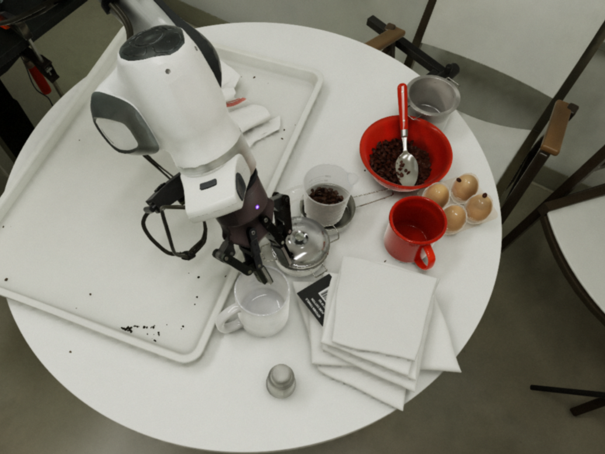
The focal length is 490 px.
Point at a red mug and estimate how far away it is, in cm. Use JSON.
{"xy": [410, 222], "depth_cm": 85.6}
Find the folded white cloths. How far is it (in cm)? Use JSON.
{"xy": [404, 297], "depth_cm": 72.8}
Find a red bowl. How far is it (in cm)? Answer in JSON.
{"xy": [442, 154], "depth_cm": 87.4}
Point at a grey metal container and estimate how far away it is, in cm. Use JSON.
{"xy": [427, 100], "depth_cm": 96.8}
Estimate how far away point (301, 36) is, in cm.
106.2
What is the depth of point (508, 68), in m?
1.341
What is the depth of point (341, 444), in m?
1.387
